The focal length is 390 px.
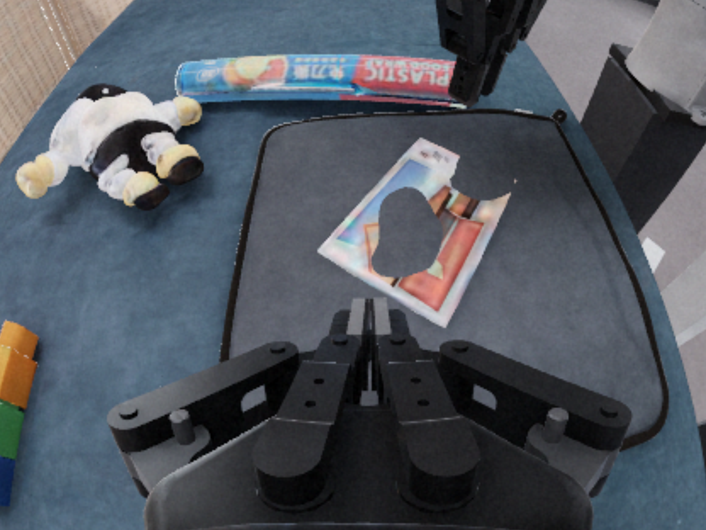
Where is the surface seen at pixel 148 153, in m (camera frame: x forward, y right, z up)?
(0.272, -0.165, 0.087)

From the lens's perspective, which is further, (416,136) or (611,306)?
(416,136)

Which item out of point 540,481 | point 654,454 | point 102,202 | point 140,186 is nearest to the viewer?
point 540,481

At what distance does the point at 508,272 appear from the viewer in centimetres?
24.3

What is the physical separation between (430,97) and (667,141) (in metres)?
0.374

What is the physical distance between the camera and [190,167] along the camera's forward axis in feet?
0.892

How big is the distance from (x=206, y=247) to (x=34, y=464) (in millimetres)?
213

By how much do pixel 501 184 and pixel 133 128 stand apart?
295mm

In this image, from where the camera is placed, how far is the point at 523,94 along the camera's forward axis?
1.183ft

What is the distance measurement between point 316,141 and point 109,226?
19.4 cm

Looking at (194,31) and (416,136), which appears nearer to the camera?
(416,136)

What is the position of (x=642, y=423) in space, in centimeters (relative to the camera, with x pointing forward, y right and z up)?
(18.0, 17.8, -10.2)

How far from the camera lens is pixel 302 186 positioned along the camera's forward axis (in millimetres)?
290

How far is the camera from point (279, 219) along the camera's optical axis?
0.273m

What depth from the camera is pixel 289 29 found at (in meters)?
0.454

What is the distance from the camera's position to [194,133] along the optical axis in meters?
0.342

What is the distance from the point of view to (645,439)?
0.174m
